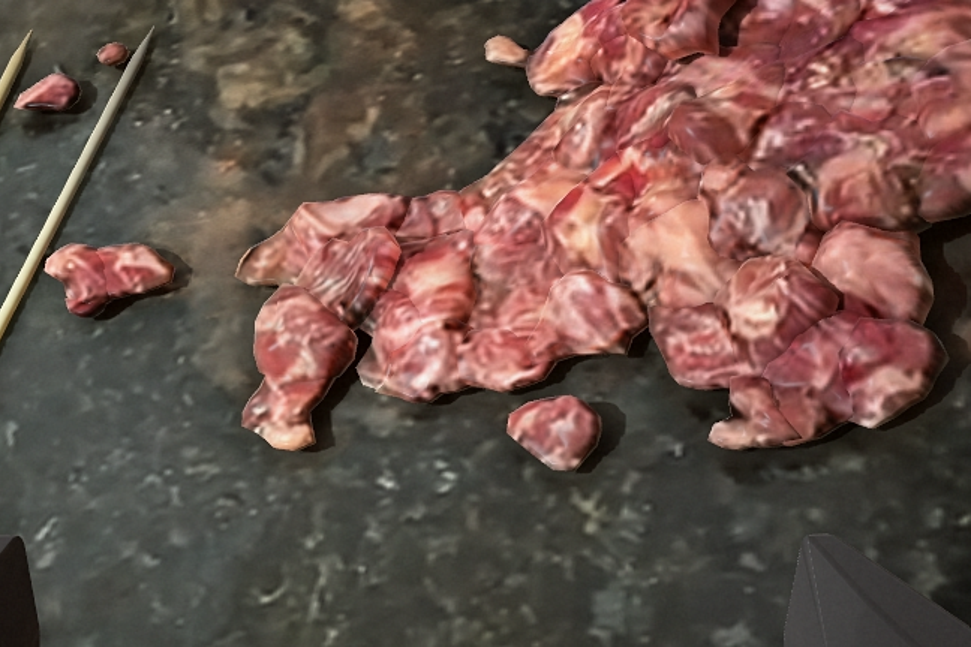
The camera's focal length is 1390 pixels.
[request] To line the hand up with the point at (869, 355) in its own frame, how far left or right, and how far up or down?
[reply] right 10.6 centimeters / down 7.8 centimeters
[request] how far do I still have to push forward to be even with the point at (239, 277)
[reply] 23.4 centimeters
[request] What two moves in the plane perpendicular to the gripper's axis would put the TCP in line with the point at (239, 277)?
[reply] left 4.5 centimeters / down 9.8 centimeters
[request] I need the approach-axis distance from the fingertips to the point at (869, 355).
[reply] 16.3 centimeters
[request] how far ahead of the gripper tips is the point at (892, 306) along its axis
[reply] 17.3 centimeters
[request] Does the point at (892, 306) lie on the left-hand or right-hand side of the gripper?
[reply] right
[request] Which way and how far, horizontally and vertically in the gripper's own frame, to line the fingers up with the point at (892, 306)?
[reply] right 11.3 centimeters / down 7.1 centimeters
